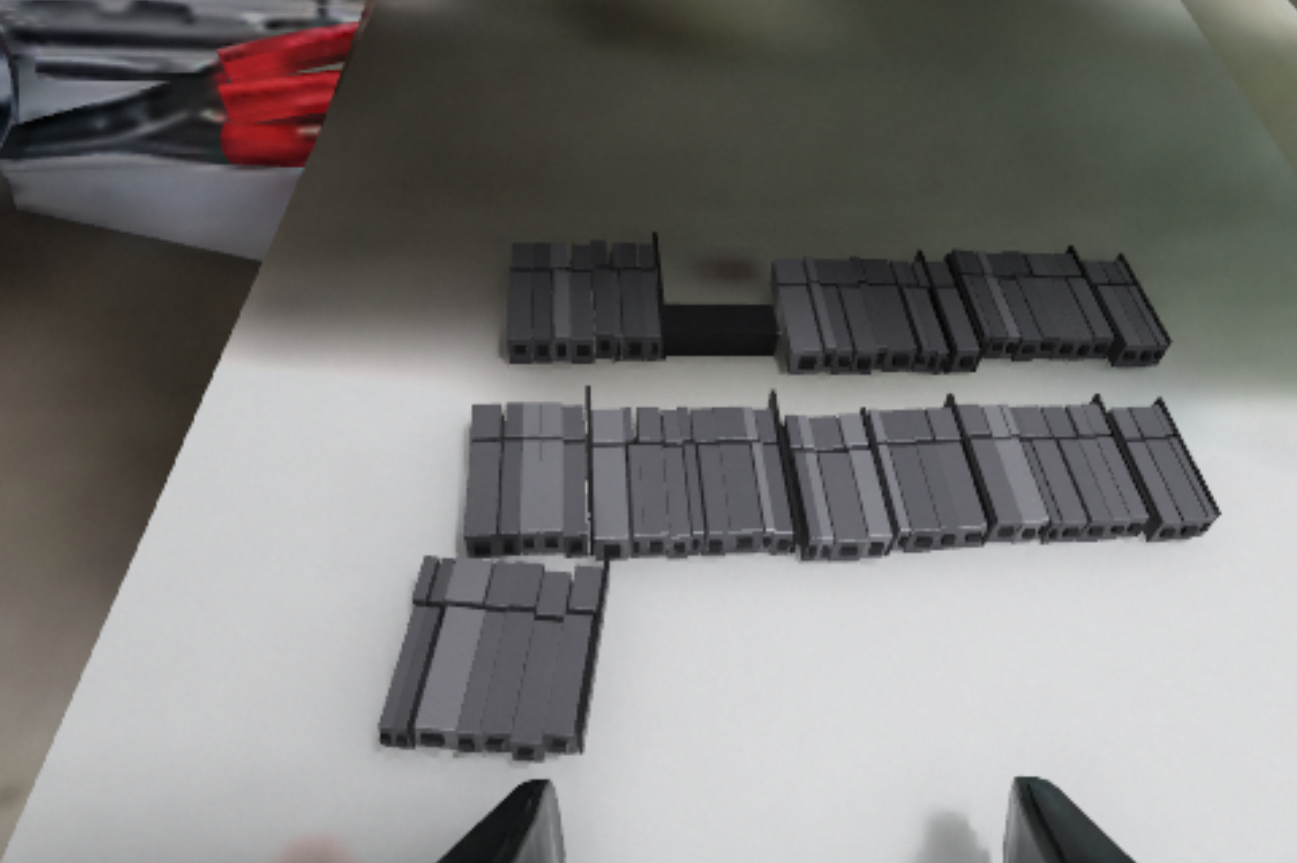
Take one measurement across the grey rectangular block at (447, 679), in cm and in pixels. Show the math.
Actual size ≈ 2.3 cm
Edges: (434, 746), (472, 558)
Apparent size = √((472 - 434)² + (746 - 558)²) = 192 px
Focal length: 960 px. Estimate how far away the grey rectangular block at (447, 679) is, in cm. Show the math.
Distance from the camera = focal length · actual size / apparent size = 960 · 2.3 / 192 = 11.5 cm
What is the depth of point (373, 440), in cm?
13.7
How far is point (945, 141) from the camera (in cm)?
21.1
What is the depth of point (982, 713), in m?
0.124
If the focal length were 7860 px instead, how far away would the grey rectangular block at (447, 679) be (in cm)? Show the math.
Distance from the camera = focal length · actual size / apparent size = 7860 · 2.3 / 192 = 94.2 cm
